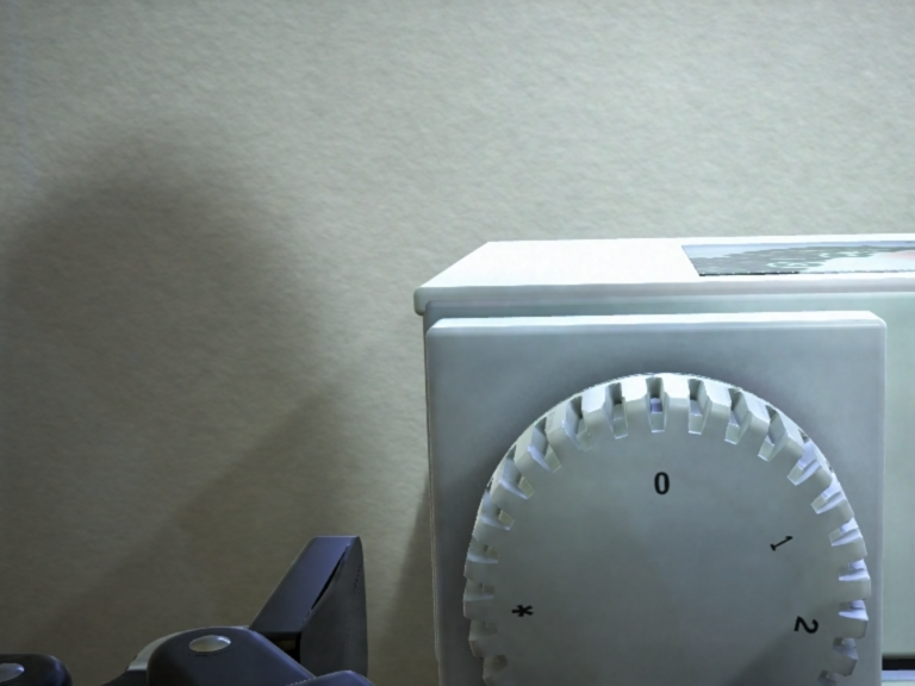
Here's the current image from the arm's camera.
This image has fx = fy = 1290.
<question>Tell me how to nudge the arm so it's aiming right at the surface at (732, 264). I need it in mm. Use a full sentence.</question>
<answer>Move 18 mm to the right and 37 mm up to align with the surface at (732, 264).</answer>
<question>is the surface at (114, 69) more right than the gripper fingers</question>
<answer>no</answer>
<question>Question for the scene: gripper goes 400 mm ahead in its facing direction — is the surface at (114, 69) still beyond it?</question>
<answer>no</answer>
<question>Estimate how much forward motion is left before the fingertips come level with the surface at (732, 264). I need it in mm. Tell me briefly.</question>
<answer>About 73 mm.</answer>
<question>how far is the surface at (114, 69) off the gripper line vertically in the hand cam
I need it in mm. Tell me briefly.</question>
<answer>Estimate: 77 mm up.</answer>
